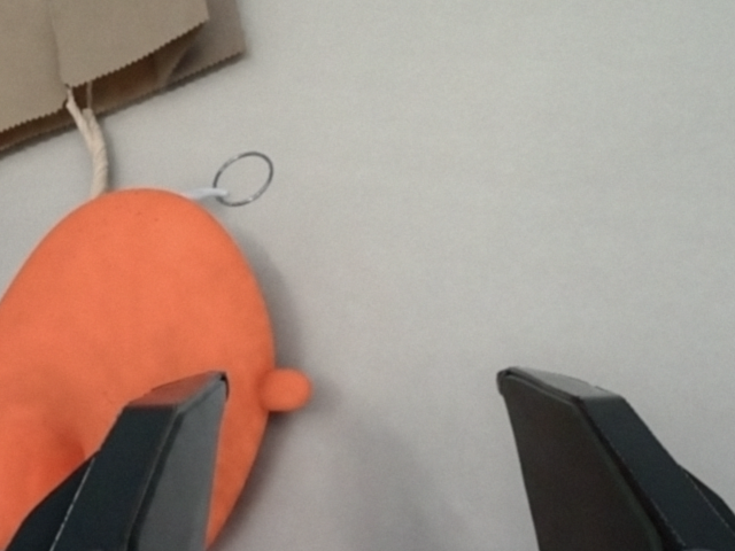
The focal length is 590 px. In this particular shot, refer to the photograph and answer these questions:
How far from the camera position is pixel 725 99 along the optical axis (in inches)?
6.90

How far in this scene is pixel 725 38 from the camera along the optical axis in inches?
7.34

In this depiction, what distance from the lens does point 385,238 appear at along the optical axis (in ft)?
0.613

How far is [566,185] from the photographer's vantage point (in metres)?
0.177

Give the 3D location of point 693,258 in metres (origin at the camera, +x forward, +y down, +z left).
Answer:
(0.153, -0.004, -0.085)

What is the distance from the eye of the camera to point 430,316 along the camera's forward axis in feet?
0.551

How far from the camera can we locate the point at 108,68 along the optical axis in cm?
24.4

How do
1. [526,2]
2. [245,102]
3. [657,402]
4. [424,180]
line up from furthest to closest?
[245,102] → [526,2] → [424,180] → [657,402]

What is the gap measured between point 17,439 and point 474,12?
0.204 meters

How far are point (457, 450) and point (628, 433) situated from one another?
3.27 inches

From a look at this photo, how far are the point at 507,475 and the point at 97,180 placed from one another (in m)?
0.186

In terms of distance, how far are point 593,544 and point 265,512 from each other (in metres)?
0.107

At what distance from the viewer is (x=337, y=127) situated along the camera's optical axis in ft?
0.716

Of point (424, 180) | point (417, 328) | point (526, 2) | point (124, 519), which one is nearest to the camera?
point (124, 519)

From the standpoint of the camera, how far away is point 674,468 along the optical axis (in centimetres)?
6.2

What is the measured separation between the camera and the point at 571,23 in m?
0.209

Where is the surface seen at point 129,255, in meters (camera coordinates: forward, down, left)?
(0.149, -0.005, 0.059)

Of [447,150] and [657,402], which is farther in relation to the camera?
[447,150]

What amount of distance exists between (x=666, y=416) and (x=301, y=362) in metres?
0.098

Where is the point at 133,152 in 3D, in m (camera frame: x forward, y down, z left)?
(0.248, -0.049, 0.095)

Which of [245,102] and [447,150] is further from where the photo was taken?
[245,102]

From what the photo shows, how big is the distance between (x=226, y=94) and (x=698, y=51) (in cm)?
16.9

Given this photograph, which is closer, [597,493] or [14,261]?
[597,493]
